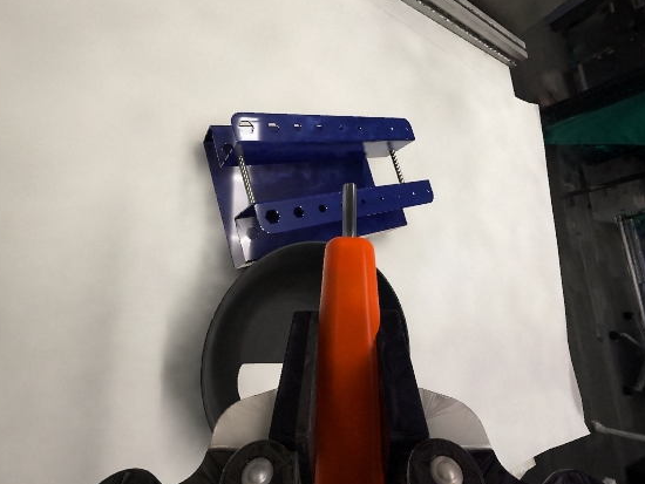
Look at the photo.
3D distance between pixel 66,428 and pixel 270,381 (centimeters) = 13.5
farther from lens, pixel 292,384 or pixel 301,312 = pixel 301,312
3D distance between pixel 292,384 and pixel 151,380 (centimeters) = 22.3
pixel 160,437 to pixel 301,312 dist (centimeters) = 21.6
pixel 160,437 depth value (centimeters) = 24.1
